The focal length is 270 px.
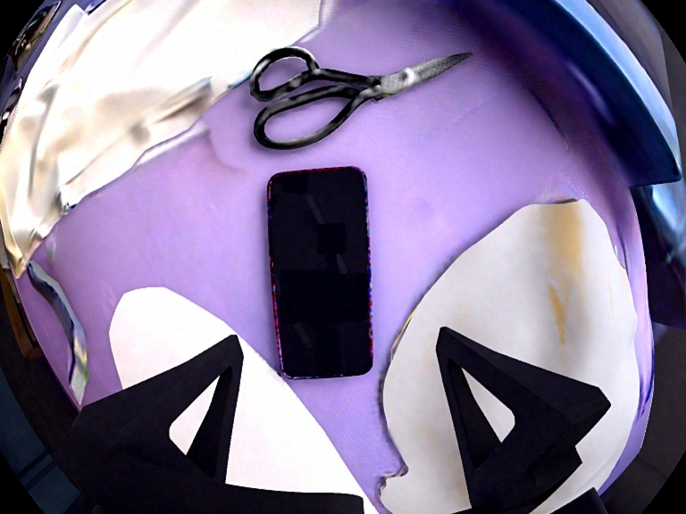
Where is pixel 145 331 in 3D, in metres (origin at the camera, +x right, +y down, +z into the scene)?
(-0.180, 0.068, 0.195)

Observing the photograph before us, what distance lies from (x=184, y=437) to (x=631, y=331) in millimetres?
506

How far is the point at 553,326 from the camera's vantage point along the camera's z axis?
175mm

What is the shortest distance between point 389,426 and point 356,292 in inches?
5.18

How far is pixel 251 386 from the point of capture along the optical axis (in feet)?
0.664

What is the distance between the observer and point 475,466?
0.070m

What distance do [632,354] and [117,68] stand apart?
690 mm

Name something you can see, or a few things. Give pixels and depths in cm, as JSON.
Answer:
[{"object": "grey fabric strip", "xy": [79, 350], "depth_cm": 18.8}, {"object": "black phone", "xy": [323, 218], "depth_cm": 18.9}]

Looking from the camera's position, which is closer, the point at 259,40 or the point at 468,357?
the point at 468,357

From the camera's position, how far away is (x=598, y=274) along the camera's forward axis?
0.160m

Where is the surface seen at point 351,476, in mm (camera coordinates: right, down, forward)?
(9, 226, 215)

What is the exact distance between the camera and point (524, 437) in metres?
0.049

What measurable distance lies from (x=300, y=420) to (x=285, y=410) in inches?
0.66

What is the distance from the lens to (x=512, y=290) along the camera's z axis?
191 millimetres

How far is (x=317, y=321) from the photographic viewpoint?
19.4 centimetres

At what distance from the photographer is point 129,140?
0.181m

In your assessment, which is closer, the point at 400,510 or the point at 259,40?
the point at 259,40

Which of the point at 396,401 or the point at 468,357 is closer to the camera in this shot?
the point at 468,357
